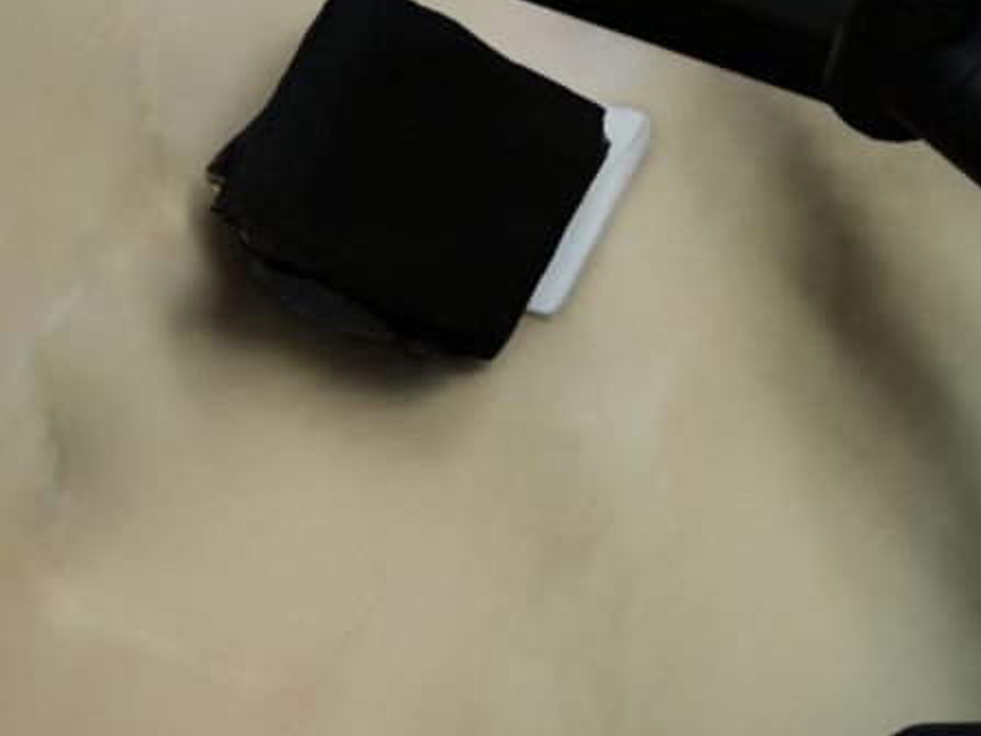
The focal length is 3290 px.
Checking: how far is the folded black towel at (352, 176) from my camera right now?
186 cm

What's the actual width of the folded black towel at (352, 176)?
17 cm

